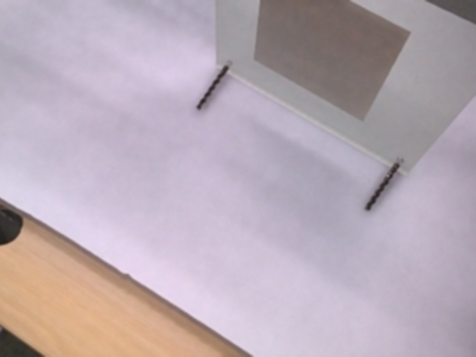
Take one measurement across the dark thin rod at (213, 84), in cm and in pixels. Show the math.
Actual span ≈ 6.2 cm
Edges: (197, 109), (227, 66)
Span in pixels = √((227 − 197)² + (109 − 66)²) = 52 px
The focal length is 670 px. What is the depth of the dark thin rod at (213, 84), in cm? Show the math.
Distance from the camera = focal length × actual span / span in pixels = 670 × 6.2 / 52 = 79.9 cm
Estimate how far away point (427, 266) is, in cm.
67.5
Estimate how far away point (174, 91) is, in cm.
76.1
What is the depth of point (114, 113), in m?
0.746
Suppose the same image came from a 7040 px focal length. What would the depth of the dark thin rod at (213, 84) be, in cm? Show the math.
Distance from the camera = focal length × actual span / span in pixels = 7040 × 6.2 / 52 = 839.4 cm
